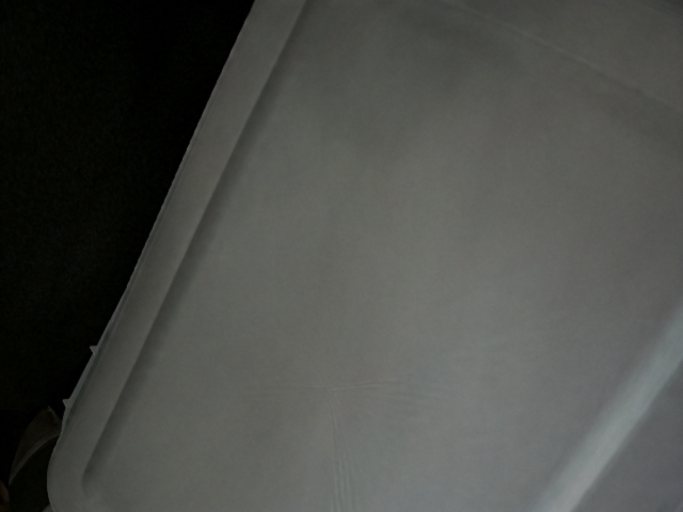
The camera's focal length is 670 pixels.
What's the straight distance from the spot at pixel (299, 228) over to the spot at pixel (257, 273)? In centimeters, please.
About 4.8 cm.

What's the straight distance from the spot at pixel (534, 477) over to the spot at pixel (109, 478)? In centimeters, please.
About 36.7 cm.

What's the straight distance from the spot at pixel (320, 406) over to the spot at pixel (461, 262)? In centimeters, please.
About 13.7 cm.

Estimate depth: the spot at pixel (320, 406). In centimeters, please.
About 42.7 cm.

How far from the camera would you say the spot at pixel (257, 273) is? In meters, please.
About 0.464 m.

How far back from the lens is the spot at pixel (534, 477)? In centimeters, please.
About 32.8 cm.

